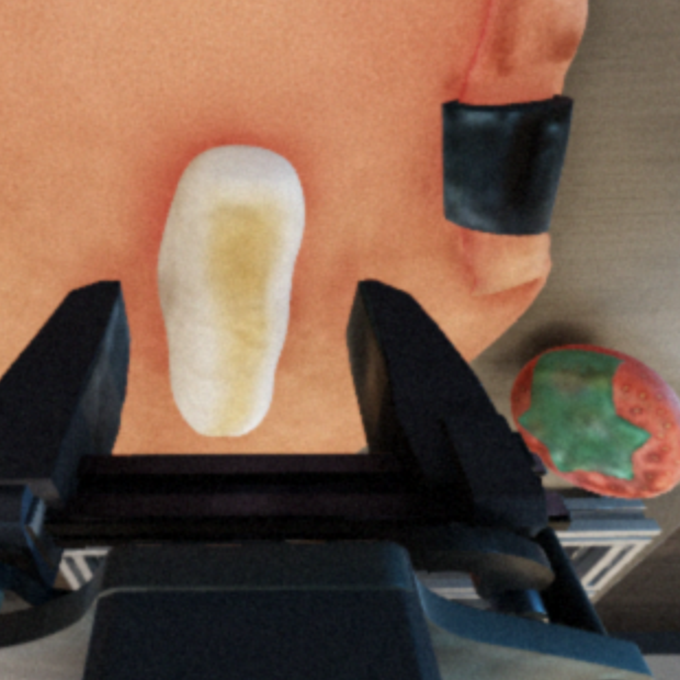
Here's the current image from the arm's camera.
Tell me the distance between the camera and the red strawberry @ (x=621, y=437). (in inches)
About 6.1 in.
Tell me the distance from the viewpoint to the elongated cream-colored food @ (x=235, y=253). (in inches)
About 3.8 in.
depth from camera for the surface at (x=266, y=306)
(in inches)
About 4.3 in.
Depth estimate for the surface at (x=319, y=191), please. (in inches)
About 4.4 in.
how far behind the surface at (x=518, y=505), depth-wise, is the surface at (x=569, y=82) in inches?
About 0.9 in.
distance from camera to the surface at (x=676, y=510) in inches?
About 16.7 in.
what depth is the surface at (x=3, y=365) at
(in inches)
About 5.5 in.
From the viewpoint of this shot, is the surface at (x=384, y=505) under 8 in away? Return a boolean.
True
